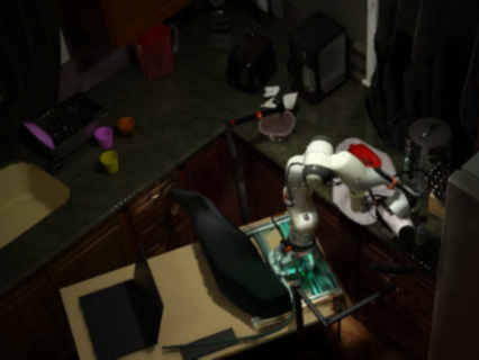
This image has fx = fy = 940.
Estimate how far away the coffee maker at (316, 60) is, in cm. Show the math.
Physical span ≈ 44.8 cm
Edges: (314, 12), (319, 103)
Apparent span = √((319 - 314)² + (103 - 12)²) = 91 px
Distance from the camera = focal length · physical span / apparent span = 940 · 44.8 / 91 = 462.8 cm
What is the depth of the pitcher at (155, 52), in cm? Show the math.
Physical span ≈ 23.6 cm
Edges: (138, 60), (179, 41)
Apparent span = √((179 - 138)² + (60 - 41)²) = 45 px
Distance from the camera = focal length · physical span / apparent span = 940 · 23.6 / 45 = 493.0 cm
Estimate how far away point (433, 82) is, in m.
4.227
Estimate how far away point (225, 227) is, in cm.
412.4
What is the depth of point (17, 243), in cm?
422.5
